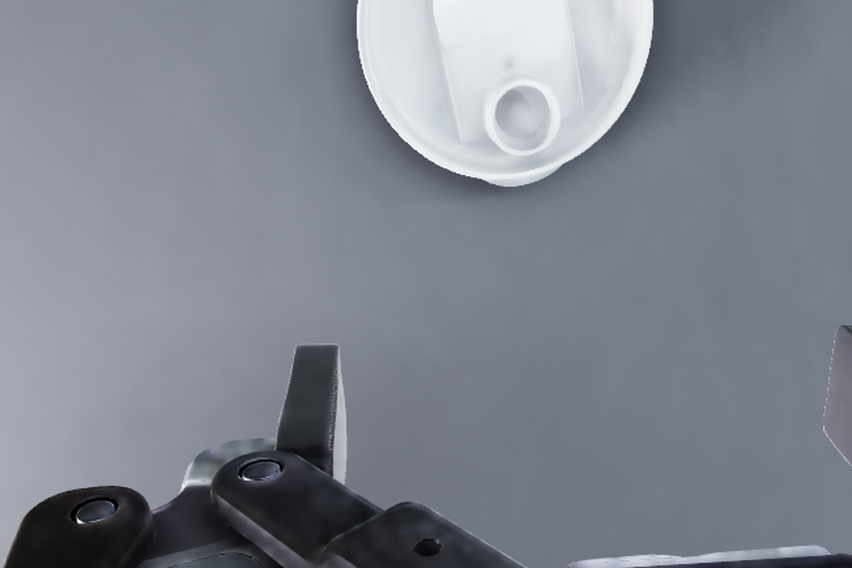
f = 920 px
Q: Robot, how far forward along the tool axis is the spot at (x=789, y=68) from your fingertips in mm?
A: 145
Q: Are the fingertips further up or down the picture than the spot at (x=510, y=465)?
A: up
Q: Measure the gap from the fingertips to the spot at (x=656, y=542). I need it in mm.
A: 220
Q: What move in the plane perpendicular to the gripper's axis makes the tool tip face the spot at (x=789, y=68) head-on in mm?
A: 97 to the right, then 30 up
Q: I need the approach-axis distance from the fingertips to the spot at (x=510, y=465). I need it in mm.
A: 145
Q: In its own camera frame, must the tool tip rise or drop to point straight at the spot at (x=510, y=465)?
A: down
